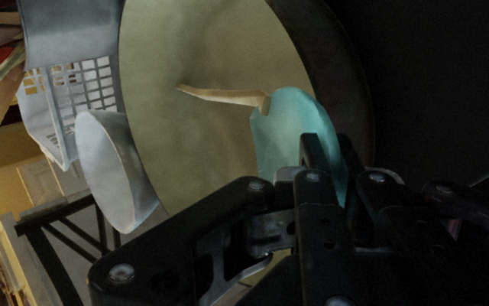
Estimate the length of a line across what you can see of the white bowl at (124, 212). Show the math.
Actual size ≈ 14.2 cm
Opposite edges: (90, 109), (137, 227)
Apparent size = √((137 - 90)² + (227 - 109)²) = 127 px
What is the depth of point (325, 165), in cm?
13.5
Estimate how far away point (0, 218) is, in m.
1.312
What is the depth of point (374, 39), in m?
0.258
